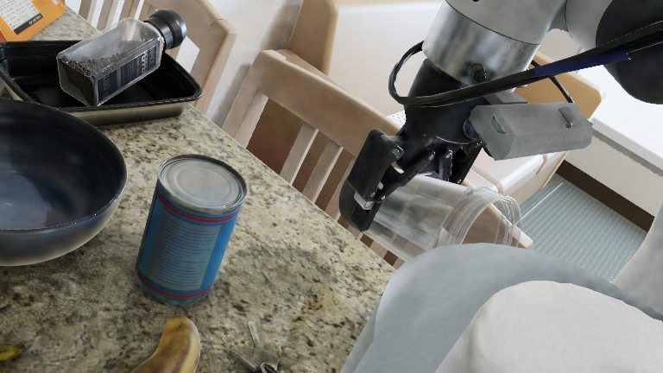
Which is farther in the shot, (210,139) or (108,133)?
(210,139)

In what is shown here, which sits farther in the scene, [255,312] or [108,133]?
[108,133]

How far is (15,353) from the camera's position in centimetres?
43.0

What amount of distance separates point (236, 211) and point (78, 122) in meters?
0.205

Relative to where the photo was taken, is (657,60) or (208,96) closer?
(657,60)

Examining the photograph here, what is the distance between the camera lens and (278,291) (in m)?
0.587

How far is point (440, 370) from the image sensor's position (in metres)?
0.209

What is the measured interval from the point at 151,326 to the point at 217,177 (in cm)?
13.6

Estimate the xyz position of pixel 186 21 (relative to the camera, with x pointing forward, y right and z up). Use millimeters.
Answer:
(951, -230, 263)

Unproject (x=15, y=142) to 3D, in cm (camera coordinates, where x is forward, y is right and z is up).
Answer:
(57.9, -30.7, 4.3)

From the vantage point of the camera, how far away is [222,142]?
76.7 cm

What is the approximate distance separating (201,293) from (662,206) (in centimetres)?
61.8

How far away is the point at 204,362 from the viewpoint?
49.0cm

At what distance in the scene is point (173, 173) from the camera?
1.613ft

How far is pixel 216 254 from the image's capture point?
1.670 feet

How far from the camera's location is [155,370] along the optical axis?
42.8cm

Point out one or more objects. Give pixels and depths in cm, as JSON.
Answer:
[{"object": "pepper container", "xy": [97, 66], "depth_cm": 68.6}, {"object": "blue can", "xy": [204, 216], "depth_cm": 47.1}]

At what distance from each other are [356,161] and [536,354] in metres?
0.344
